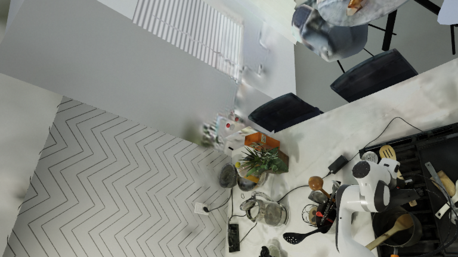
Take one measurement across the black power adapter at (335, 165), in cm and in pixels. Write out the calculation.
Physical span ~ 11.5 cm
Endpoints: (330, 171), (345, 157)
Apparent span = sqrt((345 - 330)**2 + (171 - 157)**2) = 21 px
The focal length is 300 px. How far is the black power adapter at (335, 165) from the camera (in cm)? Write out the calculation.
Distance = focal length * physical span / apparent span = 300 * 11.5 / 21 = 164.3 cm
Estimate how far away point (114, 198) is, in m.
1.801
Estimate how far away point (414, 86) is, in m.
1.498
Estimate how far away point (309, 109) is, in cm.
224.1
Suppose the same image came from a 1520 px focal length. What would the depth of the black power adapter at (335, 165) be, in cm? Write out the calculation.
Distance = focal length * physical span / apparent span = 1520 * 11.5 / 21 = 832.4 cm
